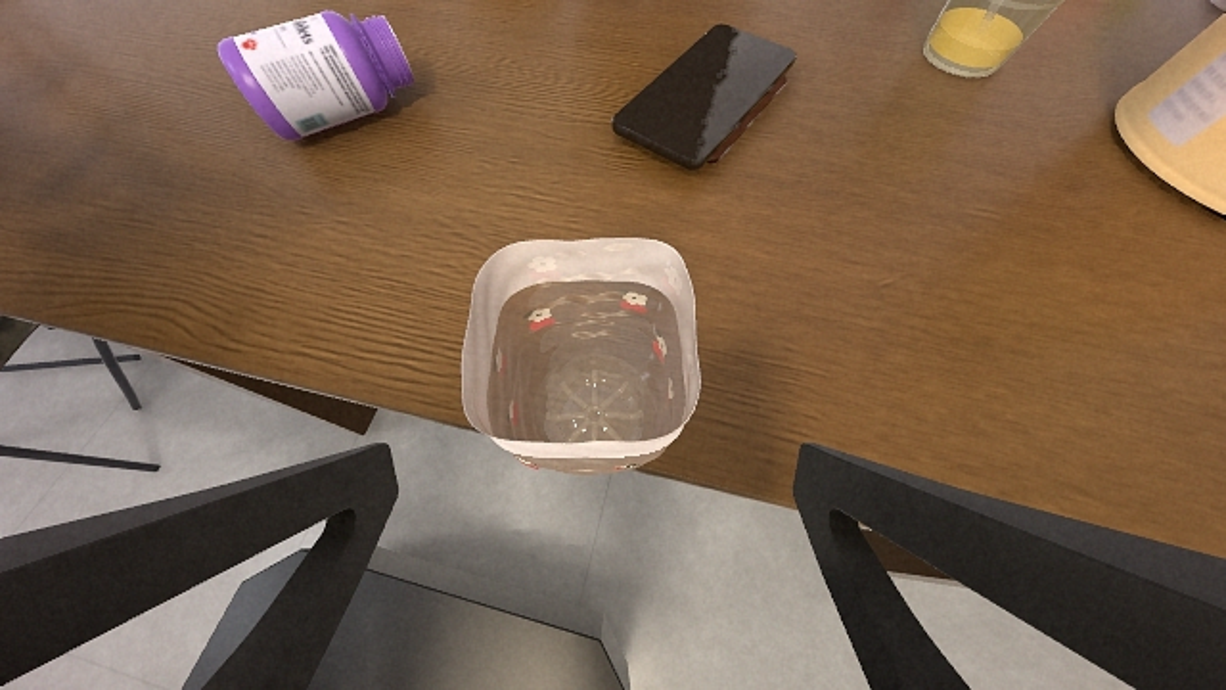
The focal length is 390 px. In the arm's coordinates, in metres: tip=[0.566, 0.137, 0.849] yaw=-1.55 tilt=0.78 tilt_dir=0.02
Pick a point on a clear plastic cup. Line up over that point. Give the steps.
Clear plastic cup: at (606, 315)
Spot straight below the gripper: (609, 526)
Offset right in the image ≈ 0.001 m
Offset up in the image ≈ 0.070 m
Image right, in the arm's axes = (cos(yaw), sin(yaw)) = (cos(-1.55), sin(-1.55)) = (0.021, -1.000)
Image up, in the arm's axes = (-sin(yaw), cos(yaw)) = (1.000, 0.021)
Move = offset right · image right + offset up · image up = 0.001 · (0.021, -1.000) + 0.070 · (1.000, 0.021) = (0.070, 0.000) m
Target = tip + move = (0.566, 0.137) + (0.070, 0.000) = (0.636, 0.137) m
Distance to move = √(0.070² + 0.000²) = 0.070 m
Lined up before moving (within 0.02 m)? 0.070 ≥ 0.02, so no
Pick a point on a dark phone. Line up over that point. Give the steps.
Dark phone: at (692, 98)
Spot straight below the gripper: (609, 526)
Offset right in the image ≈ 0.062 m
Offset up in the image ≈ 0.267 m
Image right, in the arm's axes = (cos(yaw), sin(yaw)) = (cos(-1.55), sin(-1.55)) = (0.021, -1.000)
Image up, in the arm's axes = (-sin(yaw), cos(yaw)) = (1.000, 0.021)
Move = offset right · image right + offset up · image up = 0.062 · (0.021, -1.000) + 0.267 · (1.000, 0.021) = (0.268, -0.056) m
Target = tip + move = (0.566, 0.137) + (0.268, -0.056) = (0.834, 0.081) m
Distance to move = √(0.268² + (-0.056)²) = 0.274 m
Lined up before moving (within 0.02 m)? 0.274 ≥ 0.02, so no
